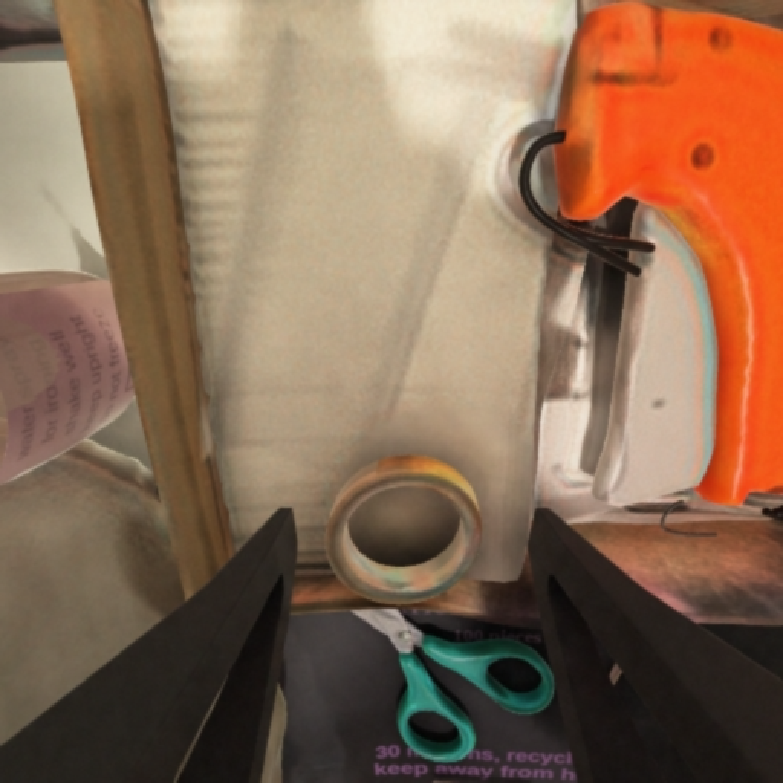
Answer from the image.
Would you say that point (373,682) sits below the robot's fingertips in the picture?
Yes.

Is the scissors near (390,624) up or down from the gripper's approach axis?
Down.

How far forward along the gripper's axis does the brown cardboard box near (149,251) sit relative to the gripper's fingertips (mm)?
23 mm.

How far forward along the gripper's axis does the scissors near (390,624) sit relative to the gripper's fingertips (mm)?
38 mm.

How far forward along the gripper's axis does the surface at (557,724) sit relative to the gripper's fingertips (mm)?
24 mm.

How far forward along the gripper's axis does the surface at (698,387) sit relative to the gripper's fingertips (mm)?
30 mm.

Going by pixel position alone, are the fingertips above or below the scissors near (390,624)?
Above.

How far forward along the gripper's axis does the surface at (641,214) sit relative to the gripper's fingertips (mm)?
39 mm.

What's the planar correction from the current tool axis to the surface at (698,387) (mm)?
79 mm to the right and 22 mm up.

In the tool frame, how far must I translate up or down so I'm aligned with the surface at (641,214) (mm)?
65 mm up.

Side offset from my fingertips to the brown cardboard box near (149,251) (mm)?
59 mm to the left.

